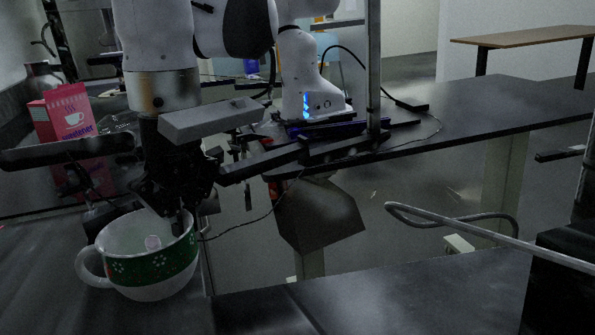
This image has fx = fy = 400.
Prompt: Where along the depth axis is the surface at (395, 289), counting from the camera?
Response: 19.8 in.

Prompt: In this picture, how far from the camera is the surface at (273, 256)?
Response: 83.3 in.

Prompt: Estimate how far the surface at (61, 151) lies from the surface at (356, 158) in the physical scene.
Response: 25.6 in.

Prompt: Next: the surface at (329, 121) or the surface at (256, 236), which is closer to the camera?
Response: The surface at (329, 121).

